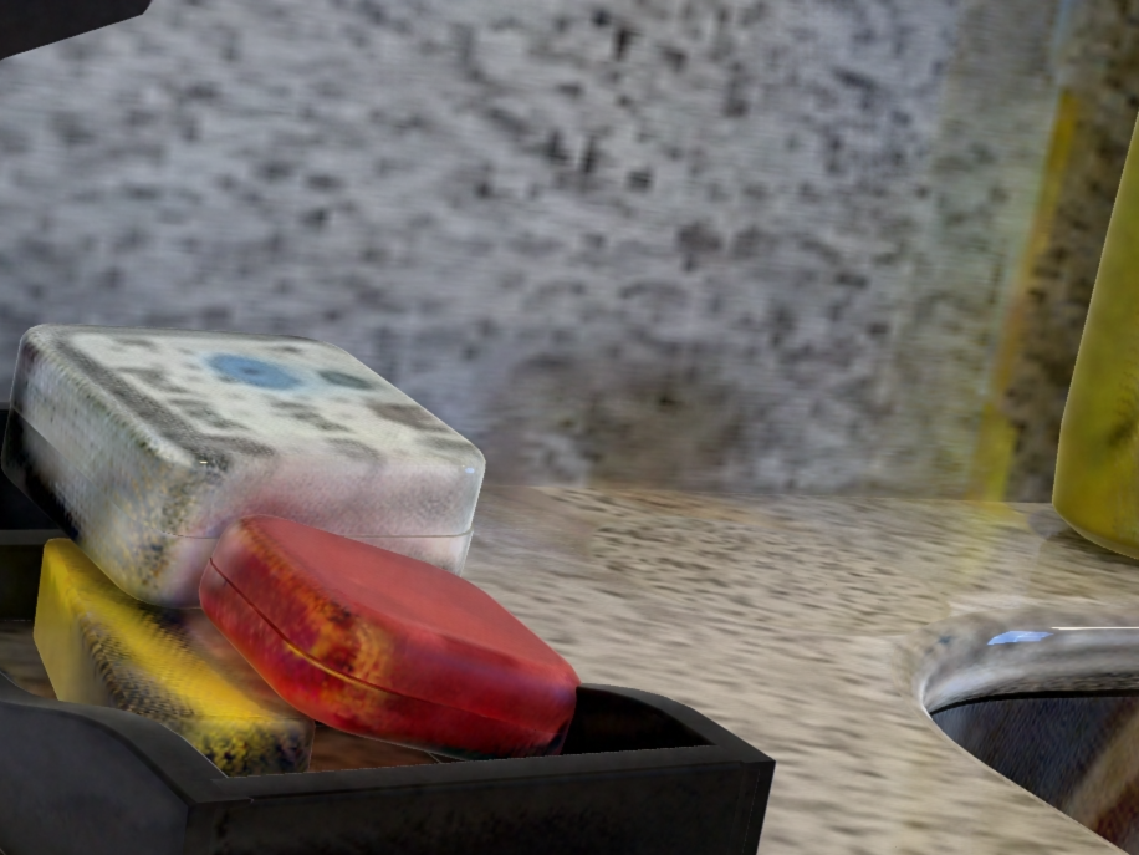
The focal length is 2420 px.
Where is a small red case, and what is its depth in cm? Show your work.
Position in the image: (383, 654)
Opposite edges: (199, 589), (575, 705)
Size in the image = √((575 - 199)² + (705 - 589)²) = 393 px
Actual size ≈ 5.7 cm
Depth = focal length · actual size / size in the image = 2420 · 5.7 / 393 = 35.1 cm
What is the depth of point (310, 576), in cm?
33.6
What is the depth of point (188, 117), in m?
0.501
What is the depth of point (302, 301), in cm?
52.5
